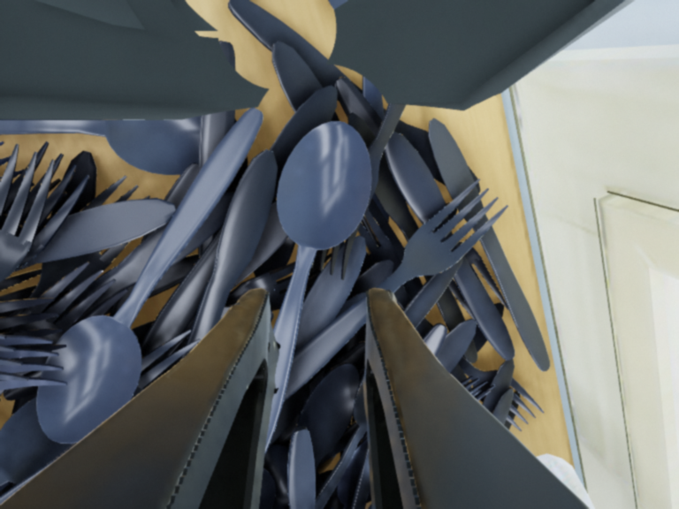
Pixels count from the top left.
<question>Is the camera closer to pixel column 330, row 88 than to the black fork @ column 10, row 262?</question>
<answer>No</answer>
<question>Checking: how far is pixel column 4, row 391 from my camera right now? Answer in centimetres.</question>
<answer>Looks like 21.4 cm.</answer>
<question>Estimate the distance between the camera and pixel column 435, row 262. Answer in centimetres.</question>
<answer>About 24.3 cm from the camera.</answer>
<question>Pixel column 355, row 436 to the black fork @ column 10, row 262, how far? Answer in centimetres.</question>
<answer>Looks like 16.2 cm.</answer>
